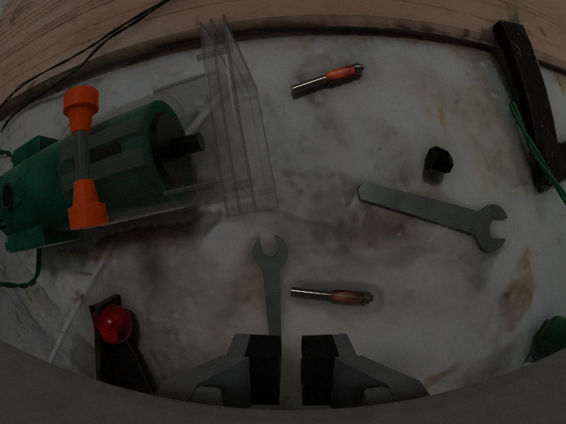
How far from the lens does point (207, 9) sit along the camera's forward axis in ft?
0.575

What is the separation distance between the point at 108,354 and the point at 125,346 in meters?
0.016

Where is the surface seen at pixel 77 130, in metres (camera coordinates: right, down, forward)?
(-0.103, -0.041, 0.110)

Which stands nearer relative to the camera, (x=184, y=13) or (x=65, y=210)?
(x=65, y=210)

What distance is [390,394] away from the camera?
4.6cm

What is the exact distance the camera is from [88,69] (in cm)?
19.0

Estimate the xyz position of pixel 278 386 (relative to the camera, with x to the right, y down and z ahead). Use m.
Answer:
(-0.001, 0.049, 0.069)

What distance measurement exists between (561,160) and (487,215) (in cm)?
11.4

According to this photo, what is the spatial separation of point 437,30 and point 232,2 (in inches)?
6.91

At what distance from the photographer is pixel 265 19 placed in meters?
0.178

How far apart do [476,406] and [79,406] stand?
0.203 feet

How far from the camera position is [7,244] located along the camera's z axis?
151 mm

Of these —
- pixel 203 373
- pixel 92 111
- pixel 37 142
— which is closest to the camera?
pixel 203 373

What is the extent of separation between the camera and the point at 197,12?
176mm

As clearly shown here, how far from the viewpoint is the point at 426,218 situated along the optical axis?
0.190 meters

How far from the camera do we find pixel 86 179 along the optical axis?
11.1 cm

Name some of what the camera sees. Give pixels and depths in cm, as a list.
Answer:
- small grey wrench (276, 262): 19.3 cm
- green handheld router (139, 134): 11.7 cm
- large grey wrench (483, 221): 18.9 cm
- green twisted cord (514, 107): 18.3 cm

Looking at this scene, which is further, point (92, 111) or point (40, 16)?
point (40, 16)
